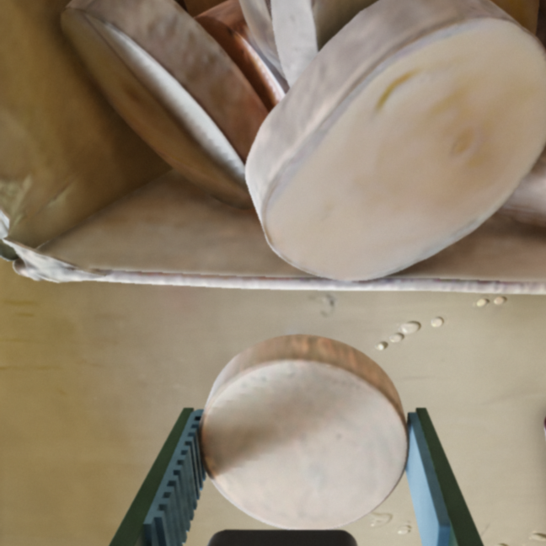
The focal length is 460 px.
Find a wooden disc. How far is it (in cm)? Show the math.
Position in the image: (328, 456)
Endpoints: (198, 432), (409, 432)
Apparent size = 409 − 198 = 211 px
True size ≈ 6.9 cm
Distance from the camera = focal length × true size / apparent size = 460 × 6.9 / 211 = 15.0 cm
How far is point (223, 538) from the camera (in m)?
0.070
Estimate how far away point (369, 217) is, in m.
0.108
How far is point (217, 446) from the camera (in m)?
0.152
